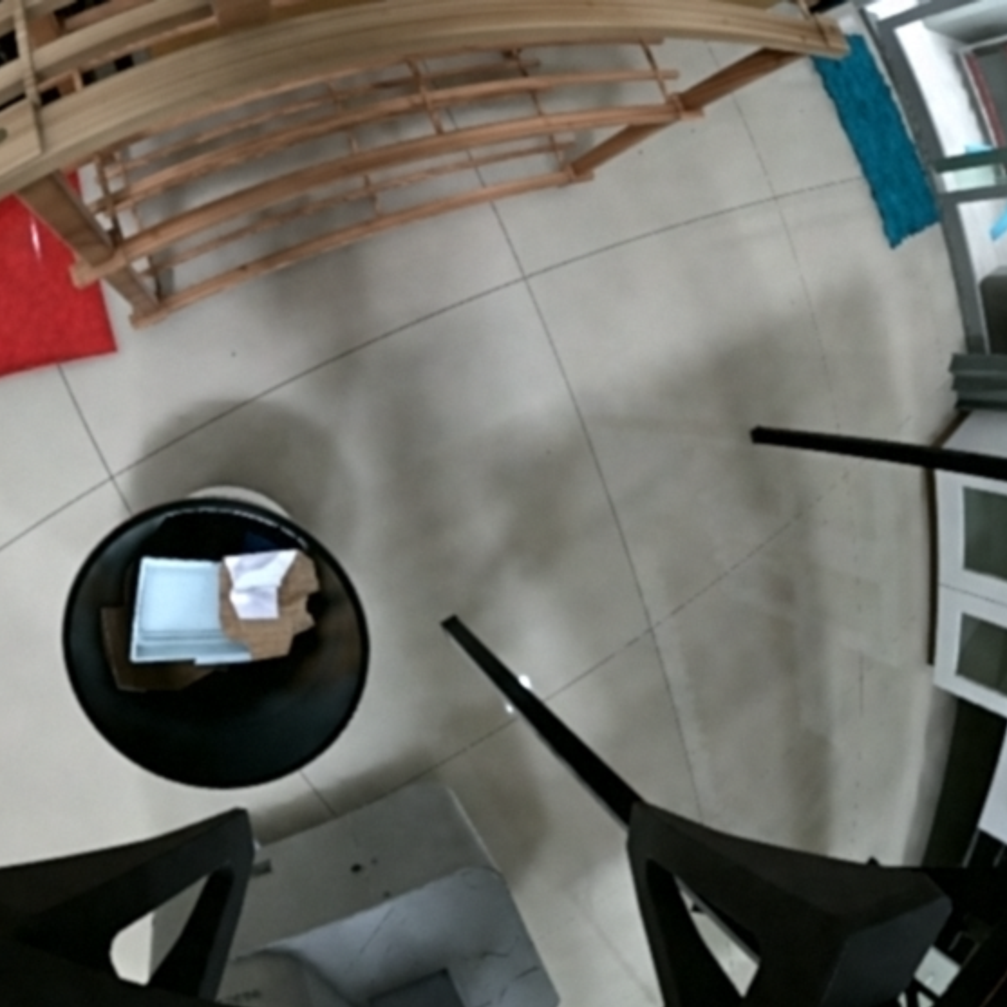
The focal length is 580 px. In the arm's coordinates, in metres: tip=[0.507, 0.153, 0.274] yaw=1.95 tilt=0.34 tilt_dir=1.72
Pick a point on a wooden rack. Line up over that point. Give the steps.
Wooden rack: pixel (183, 80)
Spot straight below the gripper: (301, 527)
Error right in the picture ≈ -0.070 m
Error up in the picture ≈ 0.246 m
Picture right, in the arm's axes = (cos(yaw), sin(yaw)) = (cos(1.95), sin(1.95)) = (-0.370, 0.929)
Picture up, in the arm's axes = (-sin(yaw), cos(yaw)) = (-0.929, -0.370)
Move = error right * picture right + error up * picture up = -0.070 * (-0.370, 0.929) + 0.246 * (-0.929, -0.370) = (-0.203, -0.156) m
Target = tip + move = (0.507, 0.153) + (-0.203, -0.156) = (0.304, -0.003) m
Length of the move = sqrt((-0.203)^2 + (-0.156)^2) = 0.256 m
Already lined up (within 0.02 m)? 0.256 >= 0.02, so no
